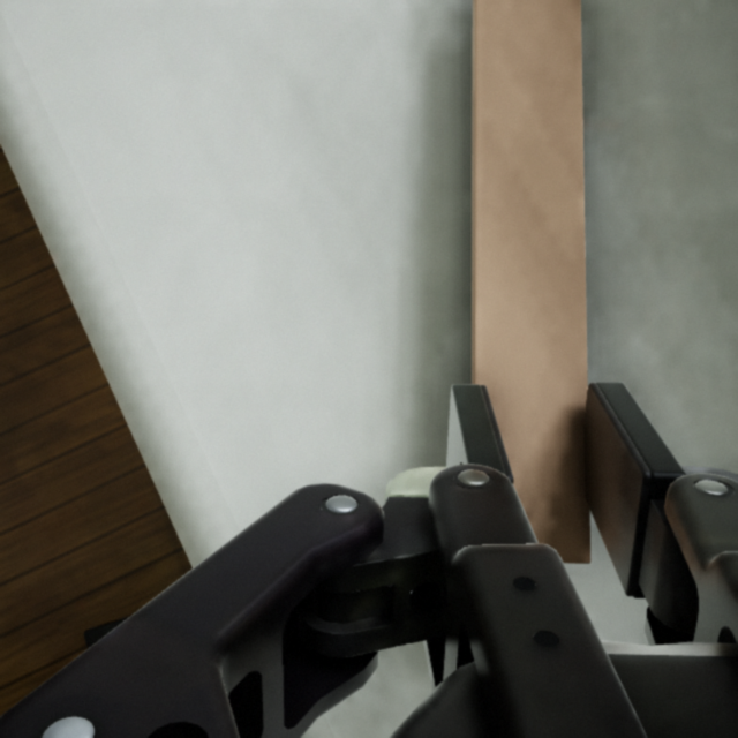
Operator: What is the distance between the surface at [296, 652] and the surface at [81, 165], measured point to point? A rough figure will do.
Robot: 13 cm
Operator: Would you say the surface at [299, 491] is behind the surface at [143, 60], depth-wise, from the camera's view? Answer yes or no.
Robot: no
Operator: what is distance of the surface at [260, 358] to the camera
A rough figure will do.
Robot: 20 cm
Operator: How far is the surface at [143, 60] away from the surface at [299, 491]? A rough figure will do.
Robot: 13 cm
Operator: Length of the straight line joining the surface at [435, 329] and the surface at [260, 358]? A rough figure will do.
Robot: 4 cm
